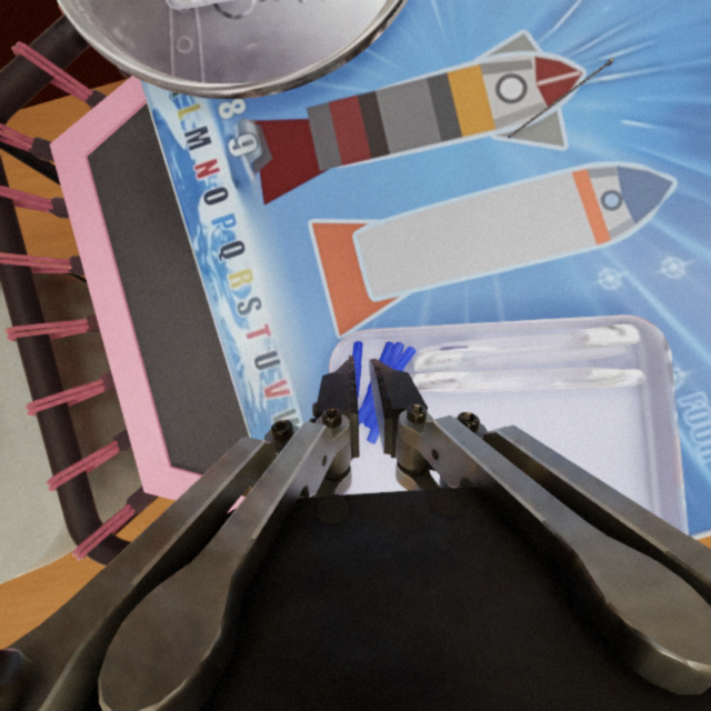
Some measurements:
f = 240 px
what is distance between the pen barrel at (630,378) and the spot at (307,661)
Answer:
200 millimeters
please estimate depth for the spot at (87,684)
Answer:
24 millimeters
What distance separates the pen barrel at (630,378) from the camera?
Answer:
140 millimeters
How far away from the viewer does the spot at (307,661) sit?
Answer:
27 millimeters
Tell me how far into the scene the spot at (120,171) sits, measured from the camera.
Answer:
370 millimeters
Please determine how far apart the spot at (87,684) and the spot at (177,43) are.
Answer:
299 millimeters
